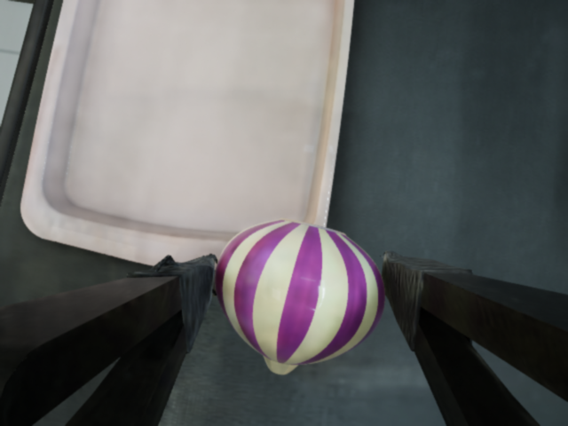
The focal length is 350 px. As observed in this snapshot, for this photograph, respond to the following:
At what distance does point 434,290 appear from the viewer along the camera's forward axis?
0.082 meters

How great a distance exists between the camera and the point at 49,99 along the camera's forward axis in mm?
173

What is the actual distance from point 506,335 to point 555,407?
0.162 meters

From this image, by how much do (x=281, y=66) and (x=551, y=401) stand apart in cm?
21.7

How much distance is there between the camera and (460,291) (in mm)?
71

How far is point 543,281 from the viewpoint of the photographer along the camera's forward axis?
175 mm

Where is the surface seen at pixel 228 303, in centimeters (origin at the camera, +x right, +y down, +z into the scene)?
(-1.6, 2.6, 10.0)

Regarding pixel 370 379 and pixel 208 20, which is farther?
pixel 208 20

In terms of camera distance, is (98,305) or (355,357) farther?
(355,357)

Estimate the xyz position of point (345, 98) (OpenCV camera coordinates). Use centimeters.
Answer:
(3.4, -6.2, 18.7)

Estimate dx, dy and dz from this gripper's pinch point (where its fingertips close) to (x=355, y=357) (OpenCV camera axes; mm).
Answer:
(30, 53, 52)

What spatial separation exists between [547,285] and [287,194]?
140 millimetres

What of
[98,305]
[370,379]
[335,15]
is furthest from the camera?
[335,15]

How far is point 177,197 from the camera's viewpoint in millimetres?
178

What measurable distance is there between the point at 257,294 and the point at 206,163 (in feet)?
0.345

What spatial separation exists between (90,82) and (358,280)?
0.582 ft

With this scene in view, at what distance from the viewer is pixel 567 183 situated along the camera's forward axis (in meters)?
0.182

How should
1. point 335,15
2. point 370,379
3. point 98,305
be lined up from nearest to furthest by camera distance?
point 98,305
point 370,379
point 335,15

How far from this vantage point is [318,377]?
6.65 inches

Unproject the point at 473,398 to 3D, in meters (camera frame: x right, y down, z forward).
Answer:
(0.041, 0.040, 0.075)

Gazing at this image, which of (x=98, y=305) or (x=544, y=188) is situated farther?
(x=544, y=188)

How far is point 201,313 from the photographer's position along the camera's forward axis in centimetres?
10.5

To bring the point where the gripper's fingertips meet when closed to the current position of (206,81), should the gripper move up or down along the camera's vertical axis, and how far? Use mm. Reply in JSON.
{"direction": "up", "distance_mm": 89}

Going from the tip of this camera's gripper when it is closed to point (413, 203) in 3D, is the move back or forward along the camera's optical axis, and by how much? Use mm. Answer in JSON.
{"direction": "forward", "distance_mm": 62}

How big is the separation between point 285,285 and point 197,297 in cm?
2.8

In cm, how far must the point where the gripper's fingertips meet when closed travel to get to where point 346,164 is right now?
8.3

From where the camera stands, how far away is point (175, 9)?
0.191 meters
